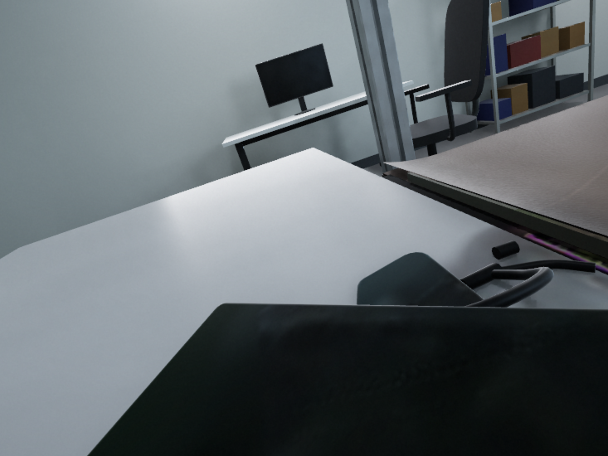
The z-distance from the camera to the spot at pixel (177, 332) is 0.236 metres.
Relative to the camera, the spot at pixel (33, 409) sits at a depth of 0.206 metres.
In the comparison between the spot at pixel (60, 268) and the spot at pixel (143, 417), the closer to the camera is the spot at pixel (143, 417).
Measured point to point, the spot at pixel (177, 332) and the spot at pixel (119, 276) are 0.194 metres apart.
